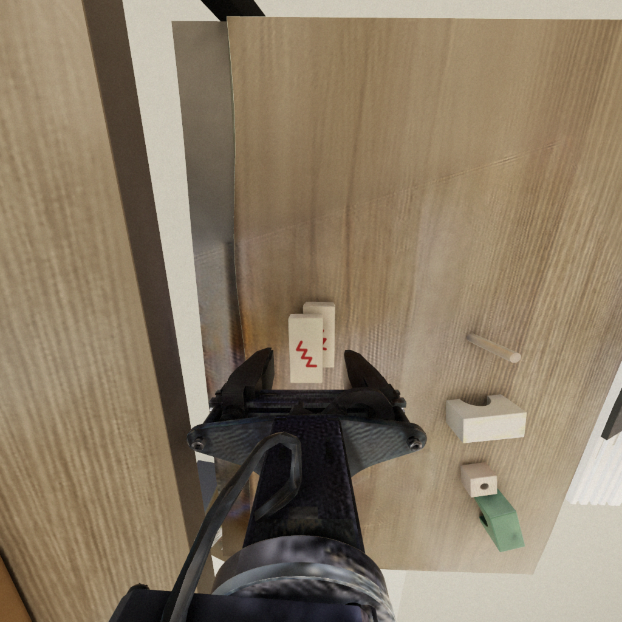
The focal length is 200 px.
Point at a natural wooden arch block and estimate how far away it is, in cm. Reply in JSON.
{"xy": [464, 416], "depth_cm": 20.0}
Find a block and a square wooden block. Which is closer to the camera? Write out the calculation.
Block: pixel (306, 349), depth ≈ 16.7 cm
Square wooden block: pixel (477, 475), depth ≈ 23.2 cm
Depths: 16.7 < 23.2
Answer: block
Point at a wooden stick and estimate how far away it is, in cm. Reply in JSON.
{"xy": [503, 350], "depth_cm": 16.9}
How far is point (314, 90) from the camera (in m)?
0.164
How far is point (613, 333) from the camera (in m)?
0.205
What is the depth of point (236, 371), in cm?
11.3
